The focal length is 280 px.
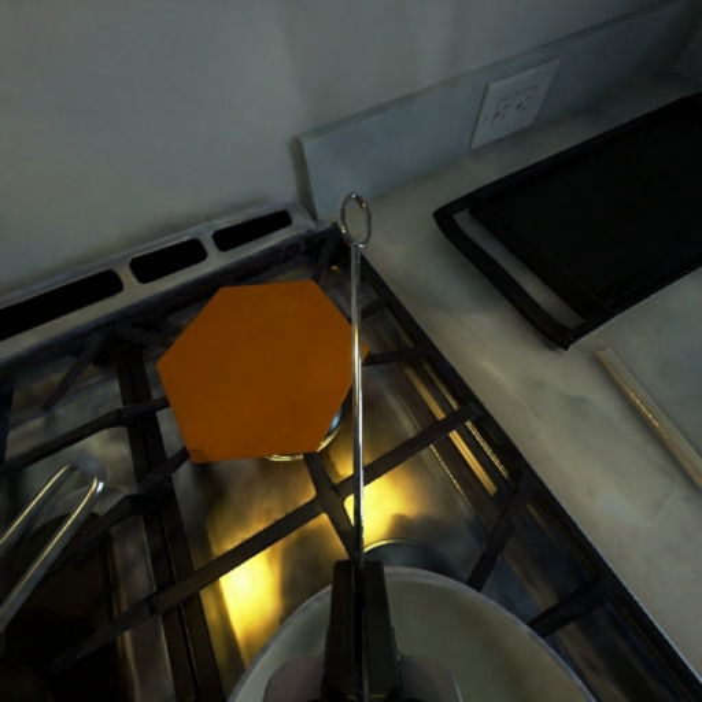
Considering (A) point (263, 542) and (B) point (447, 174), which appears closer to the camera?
(A) point (263, 542)

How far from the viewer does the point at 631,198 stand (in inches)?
14.38

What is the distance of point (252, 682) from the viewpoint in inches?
5.41

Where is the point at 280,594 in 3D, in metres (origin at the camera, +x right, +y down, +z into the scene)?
(-0.062, 0.213, 0.249)

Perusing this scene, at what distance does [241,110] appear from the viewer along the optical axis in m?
0.283

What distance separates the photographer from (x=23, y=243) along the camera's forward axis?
0.281m

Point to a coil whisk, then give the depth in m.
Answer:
[365,209], 0.107 m

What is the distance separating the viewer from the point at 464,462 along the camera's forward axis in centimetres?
26.7

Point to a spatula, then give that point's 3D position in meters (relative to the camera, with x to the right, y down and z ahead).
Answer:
(616, 370), at (0.258, 0.019, 0.277)

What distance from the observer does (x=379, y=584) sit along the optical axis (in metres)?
0.083

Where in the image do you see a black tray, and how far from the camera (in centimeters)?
(594, 213), 35.7 centimeters

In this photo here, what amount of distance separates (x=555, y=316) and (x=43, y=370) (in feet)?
1.891

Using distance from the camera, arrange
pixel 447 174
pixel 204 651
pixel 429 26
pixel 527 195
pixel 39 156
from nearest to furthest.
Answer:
pixel 204 651, pixel 39 156, pixel 429 26, pixel 527 195, pixel 447 174

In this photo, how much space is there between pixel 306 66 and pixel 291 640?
1.515ft

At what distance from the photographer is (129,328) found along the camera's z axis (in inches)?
11.45

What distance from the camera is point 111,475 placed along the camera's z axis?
0.302 m

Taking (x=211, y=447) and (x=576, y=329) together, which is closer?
(x=211, y=447)

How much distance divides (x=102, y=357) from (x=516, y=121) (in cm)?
64.2

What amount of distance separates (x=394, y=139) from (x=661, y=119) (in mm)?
433

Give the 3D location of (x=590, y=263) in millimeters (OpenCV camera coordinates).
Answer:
(273, -99, 325)

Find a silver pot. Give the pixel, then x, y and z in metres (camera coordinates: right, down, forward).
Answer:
[93,472], at (-0.105, 0.050, 0.117)

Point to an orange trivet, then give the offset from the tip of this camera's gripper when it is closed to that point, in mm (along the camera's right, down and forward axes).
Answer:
(283, 398), offset (-60, -37, 148)
